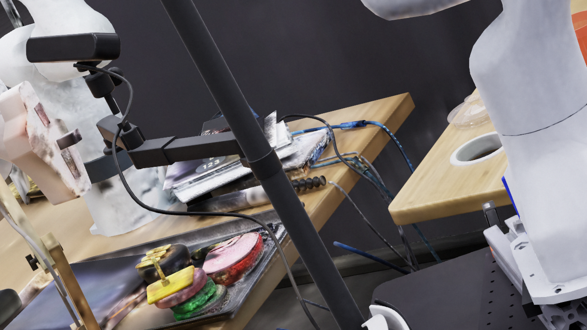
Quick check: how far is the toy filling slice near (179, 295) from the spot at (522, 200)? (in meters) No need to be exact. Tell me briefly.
About 0.8 m apart.

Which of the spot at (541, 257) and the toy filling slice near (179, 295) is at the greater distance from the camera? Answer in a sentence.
The toy filling slice near (179, 295) is the more distant one.

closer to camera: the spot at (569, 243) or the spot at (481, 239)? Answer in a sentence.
That's the spot at (569, 243).

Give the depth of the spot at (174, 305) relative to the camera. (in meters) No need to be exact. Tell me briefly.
2.3 m or so.

